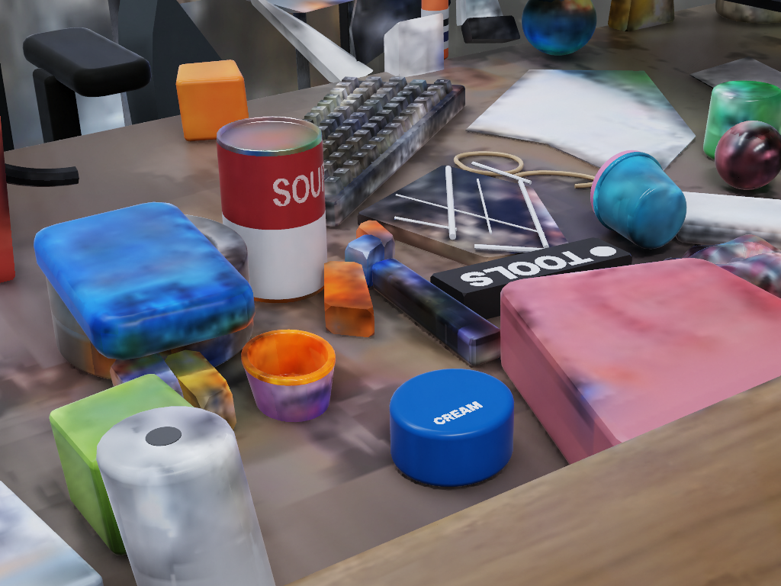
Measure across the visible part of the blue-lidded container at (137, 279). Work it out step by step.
Actual size ≈ 8.4 cm
Edge pixels: (62, 300), (224, 257)
Size in the image = √((224 − 62)² + (300 − 257)²) = 168 px
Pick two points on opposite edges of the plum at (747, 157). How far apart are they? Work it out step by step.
Actual size ≈ 4.8 cm
Edge pixels: (747, 121), (747, 189)
Size in the image = 189 − 121 = 68 px
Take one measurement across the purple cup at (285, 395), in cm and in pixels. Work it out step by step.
Actual size ≈ 3.9 cm
Edge pixels: (254, 396), (330, 394)
Size in the image = √((330 − 254)² + (396 − 394)²) = 76 px
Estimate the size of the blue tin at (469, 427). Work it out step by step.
Actual size ≈ 5.8 cm
Edge pixels: (389, 427), (513, 427)
Size in the image = 513 − 389 = 124 px
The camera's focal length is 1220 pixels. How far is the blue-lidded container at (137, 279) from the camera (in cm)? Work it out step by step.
Depth = focal length × actual size ÷ size in the image = 1220 × 8.4 ÷ 168 = 61.0 cm
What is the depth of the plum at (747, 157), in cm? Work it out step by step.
Depth = focal length × actual size ÷ size in the image = 1220 × 4.8 ÷ 68 = 86.1 cm
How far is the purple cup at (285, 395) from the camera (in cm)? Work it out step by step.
Depth = focal length × actual size ÷ size in the image = 1220 × 3.9 ÷ 76 = 62.6 cm
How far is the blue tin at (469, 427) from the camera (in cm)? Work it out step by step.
Depth = focal length × actual size ÷ size in the image = 1220 × 5.8 ÷ 124 = 57.1 cm
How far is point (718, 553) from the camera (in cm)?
33.3
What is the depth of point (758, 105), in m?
0.904
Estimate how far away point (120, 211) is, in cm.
69.2
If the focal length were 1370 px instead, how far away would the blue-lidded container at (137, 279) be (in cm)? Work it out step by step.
Depth = focal length × actual size ÷ size in the image = 1370 × 8.4 ÷ 168 = 68.5 cm
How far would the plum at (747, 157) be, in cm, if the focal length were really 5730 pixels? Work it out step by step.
Depth = focal length × actual size ÷ size in the image = 5730 × 4.8 ÷ 68 = 404.5 cm
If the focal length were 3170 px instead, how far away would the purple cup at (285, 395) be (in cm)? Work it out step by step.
Depth = focal length × actual size ÷ size in the image = 3170 × 3.9 ÷ 76 = 162.7 cm
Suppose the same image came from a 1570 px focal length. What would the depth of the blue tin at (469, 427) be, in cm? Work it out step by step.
Depth = focal length × actual size ÷ size in the image = 1570 × 5.8 ÷ 124 = 73.4 cm
